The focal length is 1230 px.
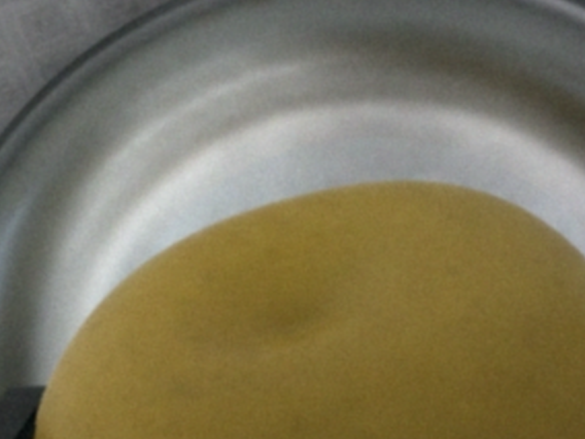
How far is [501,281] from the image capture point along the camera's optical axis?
0.404 ft

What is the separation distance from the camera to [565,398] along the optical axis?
4.52 inches

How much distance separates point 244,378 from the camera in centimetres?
11.8

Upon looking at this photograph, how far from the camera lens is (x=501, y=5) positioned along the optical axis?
0.556ft

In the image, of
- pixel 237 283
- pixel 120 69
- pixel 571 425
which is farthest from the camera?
pixel 120 69

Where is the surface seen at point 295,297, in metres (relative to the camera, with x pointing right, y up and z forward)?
(0.000, -0.009, 0.134)

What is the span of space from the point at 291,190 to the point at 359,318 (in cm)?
6.9

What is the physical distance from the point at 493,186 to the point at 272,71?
0.124 ft

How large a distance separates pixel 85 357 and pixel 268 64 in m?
0.06

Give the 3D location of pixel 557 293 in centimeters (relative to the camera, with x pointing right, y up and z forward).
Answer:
(2.7, -0.8, 12.5)

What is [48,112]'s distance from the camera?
17.6cm

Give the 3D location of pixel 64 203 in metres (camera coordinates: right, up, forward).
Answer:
(-0.035, 0.003, 0.188)

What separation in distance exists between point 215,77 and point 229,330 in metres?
0.06

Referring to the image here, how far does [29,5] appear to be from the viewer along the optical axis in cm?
18.9

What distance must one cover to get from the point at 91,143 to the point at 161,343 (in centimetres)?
6.3

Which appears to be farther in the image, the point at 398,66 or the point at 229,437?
the point at 398,66

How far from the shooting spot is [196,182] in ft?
0.62

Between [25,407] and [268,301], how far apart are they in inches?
1.25

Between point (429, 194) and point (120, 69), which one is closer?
point (429, 194)

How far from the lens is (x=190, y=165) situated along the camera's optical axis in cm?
18.9

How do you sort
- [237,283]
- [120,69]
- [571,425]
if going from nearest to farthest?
[571,425]
[237,283]
[120,69]

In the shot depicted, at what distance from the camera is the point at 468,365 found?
11.4cm

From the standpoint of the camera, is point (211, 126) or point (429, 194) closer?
point (429, 194)
